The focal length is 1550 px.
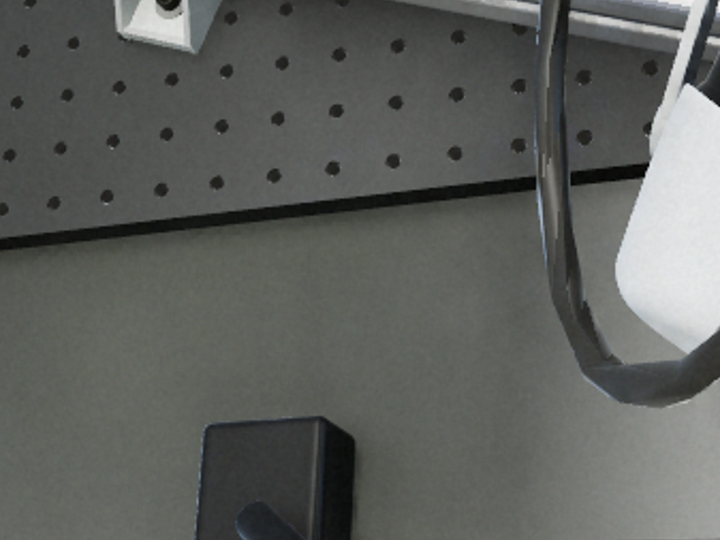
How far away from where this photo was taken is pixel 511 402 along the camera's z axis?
56.4cm

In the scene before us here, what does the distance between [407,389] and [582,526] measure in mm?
87

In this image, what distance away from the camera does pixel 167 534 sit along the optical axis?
59.7cm

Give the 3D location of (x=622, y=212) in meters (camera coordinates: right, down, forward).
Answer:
(0.098, -0.021, 0.574)

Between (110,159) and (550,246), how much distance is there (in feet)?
1.440

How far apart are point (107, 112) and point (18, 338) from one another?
4.05 inches

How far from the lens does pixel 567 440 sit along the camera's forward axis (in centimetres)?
55.1

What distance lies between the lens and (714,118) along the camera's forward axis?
0.400 m

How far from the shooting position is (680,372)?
0.640 feet

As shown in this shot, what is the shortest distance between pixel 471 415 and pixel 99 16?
0.255 metres

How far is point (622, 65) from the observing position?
22.88 inches

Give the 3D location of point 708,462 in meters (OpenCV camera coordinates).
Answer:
(0.120, 0.066, 0.529)

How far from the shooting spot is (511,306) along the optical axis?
0.577 metres

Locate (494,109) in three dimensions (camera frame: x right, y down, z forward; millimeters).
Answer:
(52, -62, 595)

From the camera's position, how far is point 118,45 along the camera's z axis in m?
0.676

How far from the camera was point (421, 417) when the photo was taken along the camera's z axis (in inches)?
22.64
